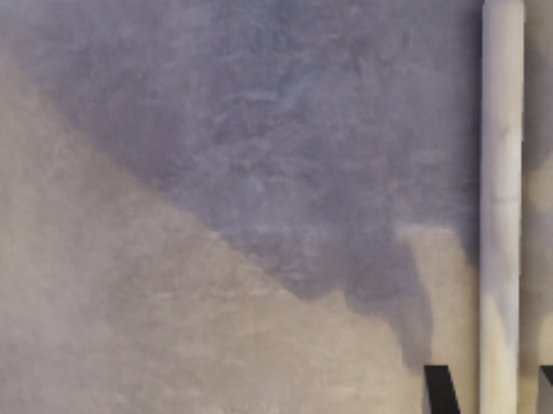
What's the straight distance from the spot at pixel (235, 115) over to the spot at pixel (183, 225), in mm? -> 36
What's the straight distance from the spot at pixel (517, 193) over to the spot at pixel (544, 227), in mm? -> 17
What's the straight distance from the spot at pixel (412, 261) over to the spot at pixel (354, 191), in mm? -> 28
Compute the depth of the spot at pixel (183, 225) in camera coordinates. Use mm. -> 180
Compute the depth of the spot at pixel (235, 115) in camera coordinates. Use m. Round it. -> 0.17
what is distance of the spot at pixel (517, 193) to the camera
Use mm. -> 153
